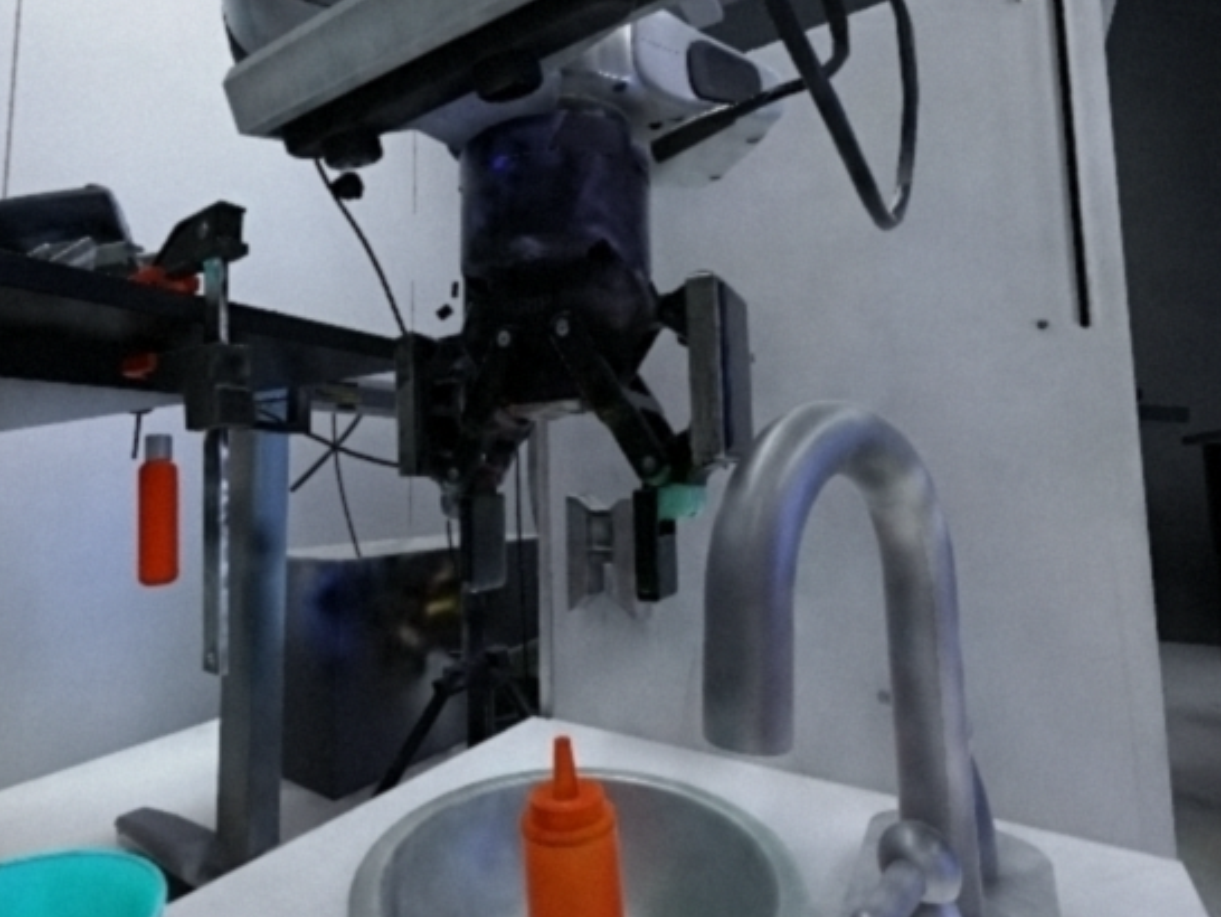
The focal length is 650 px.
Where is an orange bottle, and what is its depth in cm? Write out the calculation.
Pixel: (591, 902)
Endpoints: (525, 899), (621, 891)
Size in the image = sqrt((621 - 525)^2 + (899 - 891)^2) = 96 px
Physical size: about 3.4 cm
Distance from the camera = focal length * physical size / size in the image = 650 * 3.4 / 96 = 23.0 cm
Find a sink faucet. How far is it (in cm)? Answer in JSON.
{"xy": [902, 493], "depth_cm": 18.0}
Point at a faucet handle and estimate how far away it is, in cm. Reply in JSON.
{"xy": [933, 868], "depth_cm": 14.0}
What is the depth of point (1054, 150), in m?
0.284
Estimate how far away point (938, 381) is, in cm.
30.3
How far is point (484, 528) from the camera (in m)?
0.259
